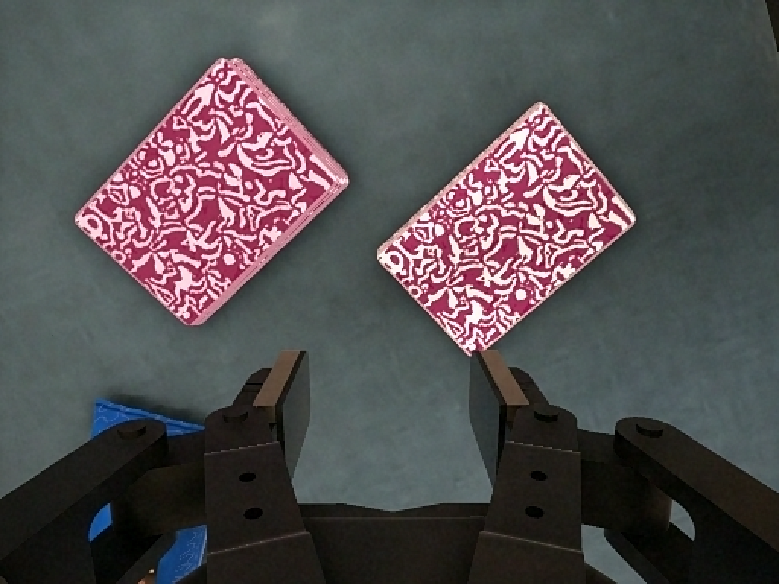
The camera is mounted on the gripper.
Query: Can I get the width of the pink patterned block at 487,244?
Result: 6.4cm
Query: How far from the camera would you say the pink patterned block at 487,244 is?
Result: 23.0cm
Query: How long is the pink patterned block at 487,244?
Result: 9.0cm
